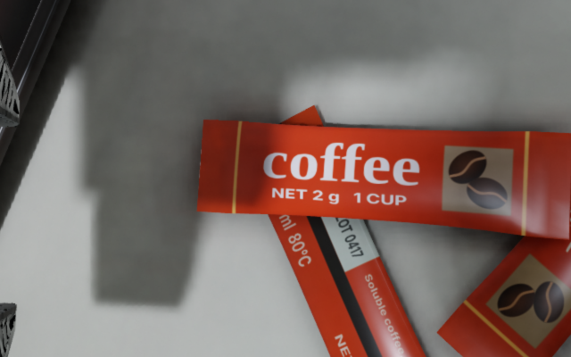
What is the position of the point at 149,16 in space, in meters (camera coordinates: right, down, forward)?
(-0.039, -0.047, 0.257)

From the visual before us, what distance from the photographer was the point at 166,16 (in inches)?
10.04

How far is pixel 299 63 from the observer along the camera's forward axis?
0.24 meters

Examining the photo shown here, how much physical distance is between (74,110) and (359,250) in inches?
3.85

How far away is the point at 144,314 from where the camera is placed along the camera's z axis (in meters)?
0.26

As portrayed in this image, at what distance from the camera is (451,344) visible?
0.723ft

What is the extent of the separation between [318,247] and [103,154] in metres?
0.07

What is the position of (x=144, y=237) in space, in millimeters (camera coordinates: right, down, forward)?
(-40, 17, 255)

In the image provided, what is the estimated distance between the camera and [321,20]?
239 mm

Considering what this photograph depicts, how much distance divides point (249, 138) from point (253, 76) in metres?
0.02

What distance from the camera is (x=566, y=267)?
0.21 metres

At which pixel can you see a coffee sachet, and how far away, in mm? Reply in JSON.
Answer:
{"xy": [263, 170], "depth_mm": 232}

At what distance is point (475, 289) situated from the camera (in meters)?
0.22

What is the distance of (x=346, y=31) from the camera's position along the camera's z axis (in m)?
0.24
